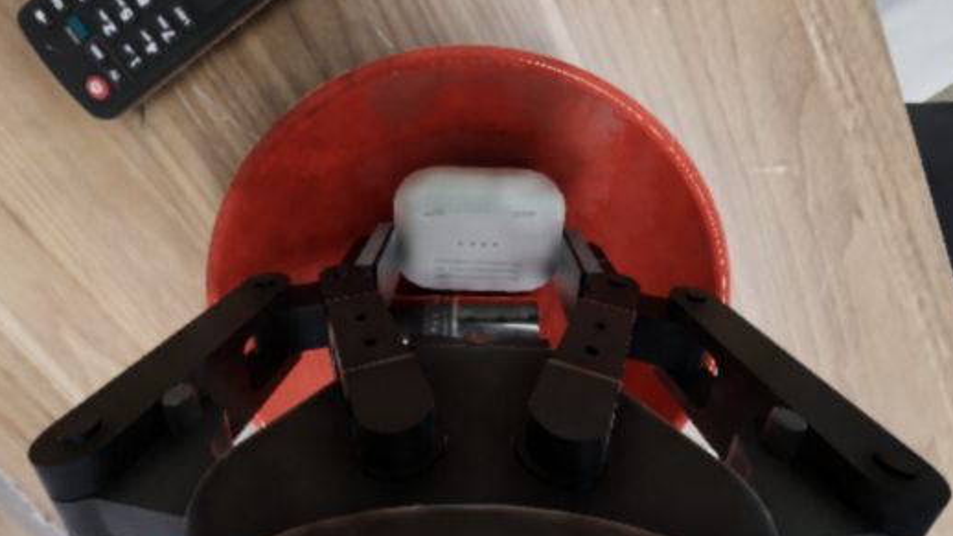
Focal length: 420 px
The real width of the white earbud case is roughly 5.7 centimetres.
